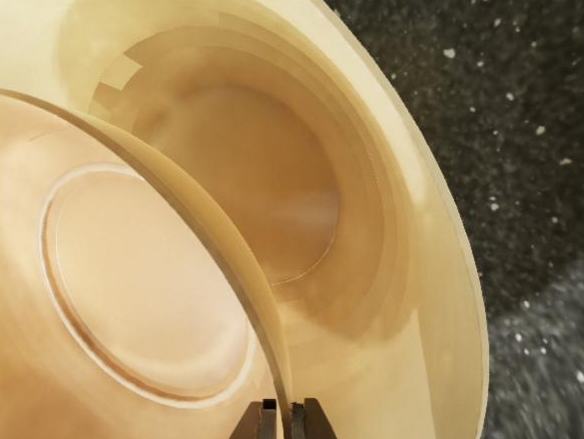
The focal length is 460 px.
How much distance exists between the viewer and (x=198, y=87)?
156mm

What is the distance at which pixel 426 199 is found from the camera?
7.6 centimetres

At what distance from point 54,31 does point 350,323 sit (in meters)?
0.12

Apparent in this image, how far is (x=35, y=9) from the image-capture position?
0.12 m

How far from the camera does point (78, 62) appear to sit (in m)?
0.14

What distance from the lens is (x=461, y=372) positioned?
3.19 inches

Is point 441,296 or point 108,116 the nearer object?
point 441,296

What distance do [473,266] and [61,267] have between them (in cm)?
13.2

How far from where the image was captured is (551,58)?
0.374 ft

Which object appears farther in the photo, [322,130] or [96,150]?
[322,130]

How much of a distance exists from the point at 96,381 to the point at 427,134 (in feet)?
0.45

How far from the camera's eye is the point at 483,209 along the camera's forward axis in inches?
5.57

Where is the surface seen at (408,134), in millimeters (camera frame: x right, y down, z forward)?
(15, -11, 60)

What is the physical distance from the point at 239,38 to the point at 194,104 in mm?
38

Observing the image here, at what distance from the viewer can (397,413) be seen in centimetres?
11.3

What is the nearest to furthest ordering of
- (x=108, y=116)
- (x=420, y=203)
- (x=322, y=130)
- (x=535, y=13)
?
(x=420, y=203)
(x=535, y=13)
(x=322, y=130)
(x=108, y=116)

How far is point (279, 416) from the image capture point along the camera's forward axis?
107 mm

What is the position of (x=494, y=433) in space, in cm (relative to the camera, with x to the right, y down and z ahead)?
(6.0, 6.3, 13.8)

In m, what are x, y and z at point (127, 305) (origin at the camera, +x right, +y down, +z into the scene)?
(-0.051, 0.027, 0.142)

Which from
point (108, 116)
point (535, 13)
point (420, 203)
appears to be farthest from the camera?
point (108, 116)

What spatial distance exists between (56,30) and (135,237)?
63mm

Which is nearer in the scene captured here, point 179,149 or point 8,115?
point 8,115
